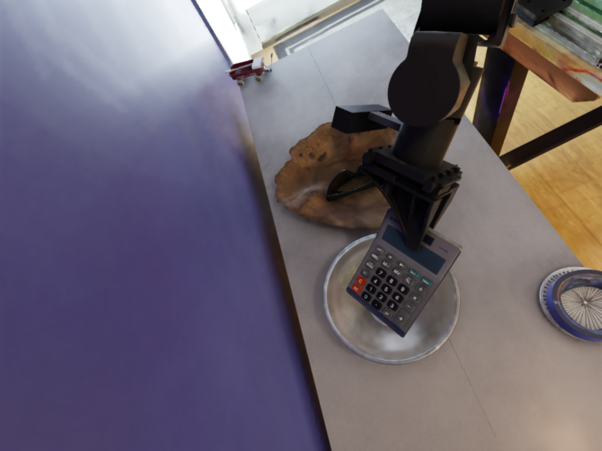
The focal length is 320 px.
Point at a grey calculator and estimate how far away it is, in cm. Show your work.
Location: (402, 284)
Endpoints: (366, 253), (434, 293)
Apparent size = √((434 − 366)² + (293 − 253)²) = 79 px
Physical size ≈ 9.9 cm
Distance from the camera = focal length × physical size / apparent size = 320 × 9.9 / 79 = 40.1 cm
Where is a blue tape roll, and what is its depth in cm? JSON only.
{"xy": [589, 278], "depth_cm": 44.5}
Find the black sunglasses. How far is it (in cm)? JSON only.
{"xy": [332, 187], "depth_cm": 63.3}
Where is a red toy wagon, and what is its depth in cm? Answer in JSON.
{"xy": [238, 75], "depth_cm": 88.7}
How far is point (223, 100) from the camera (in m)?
0.858
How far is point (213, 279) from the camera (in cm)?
38.4
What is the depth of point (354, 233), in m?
0.616
